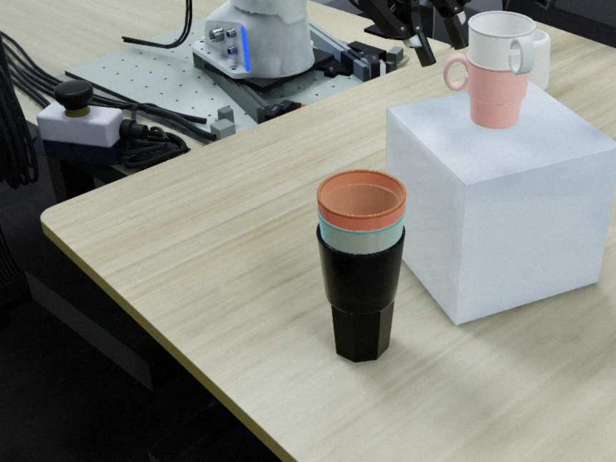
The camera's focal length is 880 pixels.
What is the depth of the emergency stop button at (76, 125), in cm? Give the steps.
Real size ≈ 13.0 cm
Endpoints: (49, 105), (120, 159)
Apparent size = √((120 - 49)² + (159 - 105)²) = 89 px
Distance from the camera = focal length × real size / apparent size = 880 × 13.0 / 89 = 128.5 cm
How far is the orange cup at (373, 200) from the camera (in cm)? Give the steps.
Real size ≈ 7.4 cm
Endpoints: (317, 200), (405, 200)
Apparent size = 405 - 317 = 88 px
Distance from the camera = focal length × real size / apparent size = 880 × 7.4 / 88 = 74.0 cm
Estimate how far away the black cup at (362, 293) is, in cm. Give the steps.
Real size ≈ 6.3 cm
Endpoints: (325, 292), (396, 294)
Apparent size = √((396 - 325)² + (294 - 292)²) = 71 px
Distance from the camera = focal length × real size / apparent size = 880 × 6.3 / 71 = 78.1 cm
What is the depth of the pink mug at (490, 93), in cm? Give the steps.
Real size ≈ 7.8 cm
Endpoints: (443, 77), (520, 104)
Apparent size = √((520 - 443)² + (104 - 77)²) = 82 px
Distance from the camera = focal length × real size / apparent size = 880 × 7.8 / 82 = 83.7 cm
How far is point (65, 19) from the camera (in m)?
1.812
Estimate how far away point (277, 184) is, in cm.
107.2
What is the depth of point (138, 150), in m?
1.267
